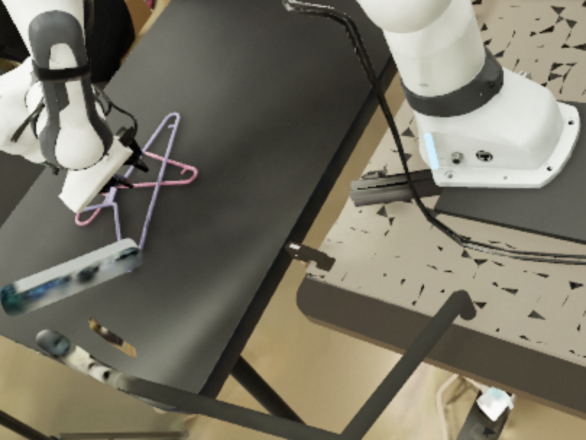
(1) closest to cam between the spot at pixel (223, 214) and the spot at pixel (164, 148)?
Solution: The spot at pixel (223, 214)
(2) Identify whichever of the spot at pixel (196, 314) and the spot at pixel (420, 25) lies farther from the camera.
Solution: The spot at pixel (196, 314)
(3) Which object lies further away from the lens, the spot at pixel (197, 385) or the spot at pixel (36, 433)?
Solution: The spot at pixel (36, 433)
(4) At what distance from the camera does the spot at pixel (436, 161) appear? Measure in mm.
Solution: Approx. 989mm
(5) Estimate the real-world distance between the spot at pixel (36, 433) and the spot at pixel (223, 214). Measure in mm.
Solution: Approx. 689mm
